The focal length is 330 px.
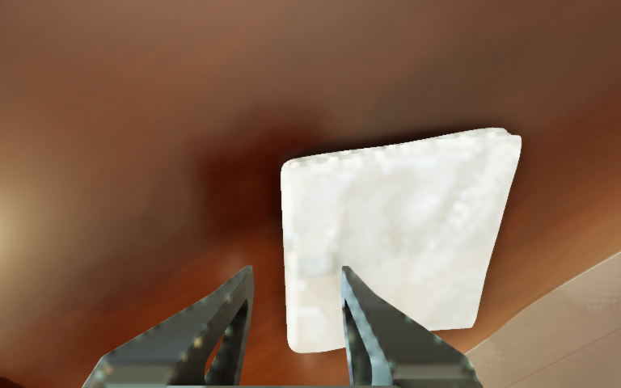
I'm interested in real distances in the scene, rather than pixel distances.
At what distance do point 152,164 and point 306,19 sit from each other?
0.284 feet

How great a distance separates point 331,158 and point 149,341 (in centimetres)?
9.5

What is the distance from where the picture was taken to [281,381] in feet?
0.668

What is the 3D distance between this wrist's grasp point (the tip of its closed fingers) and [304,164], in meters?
0.051

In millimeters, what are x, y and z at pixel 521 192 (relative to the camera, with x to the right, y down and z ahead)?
(112, -1, 175)

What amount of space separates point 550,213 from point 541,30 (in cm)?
9.8

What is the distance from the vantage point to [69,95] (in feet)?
0.410

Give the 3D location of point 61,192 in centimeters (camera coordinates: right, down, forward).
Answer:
(-10.5, -0.1, 13.8)

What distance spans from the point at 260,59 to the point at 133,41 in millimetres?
46

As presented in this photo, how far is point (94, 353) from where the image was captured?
173mm

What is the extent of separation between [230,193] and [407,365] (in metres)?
0.104

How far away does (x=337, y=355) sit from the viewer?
202mm

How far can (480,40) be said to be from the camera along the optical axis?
0.141 m

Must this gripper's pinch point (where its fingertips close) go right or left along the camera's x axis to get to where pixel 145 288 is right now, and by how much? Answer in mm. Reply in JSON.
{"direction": "left", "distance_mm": 76}

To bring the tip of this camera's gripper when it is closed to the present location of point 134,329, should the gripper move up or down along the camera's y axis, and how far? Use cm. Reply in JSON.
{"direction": "down", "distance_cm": 3.3}

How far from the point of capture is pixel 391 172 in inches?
5.68

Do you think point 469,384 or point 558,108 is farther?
point 558,108

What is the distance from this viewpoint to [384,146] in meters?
0.149

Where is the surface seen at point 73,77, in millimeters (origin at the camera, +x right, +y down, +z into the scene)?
(-88, -44, 123)

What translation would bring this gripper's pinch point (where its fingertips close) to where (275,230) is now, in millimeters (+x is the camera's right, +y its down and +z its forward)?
(-11, -20, 12)

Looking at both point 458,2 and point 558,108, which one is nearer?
point 458,2

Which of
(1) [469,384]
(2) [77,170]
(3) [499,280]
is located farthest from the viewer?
(3) [499,280]

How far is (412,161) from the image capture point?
0.144m

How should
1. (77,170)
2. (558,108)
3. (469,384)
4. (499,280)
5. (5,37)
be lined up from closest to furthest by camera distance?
(469,384) < (5,37) < (77,170) < (558,108) < (499,280)

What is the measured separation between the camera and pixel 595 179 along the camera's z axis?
180 millimetres

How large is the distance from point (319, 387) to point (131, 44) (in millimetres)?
129

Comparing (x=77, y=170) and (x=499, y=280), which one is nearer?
(x=77, y=170)
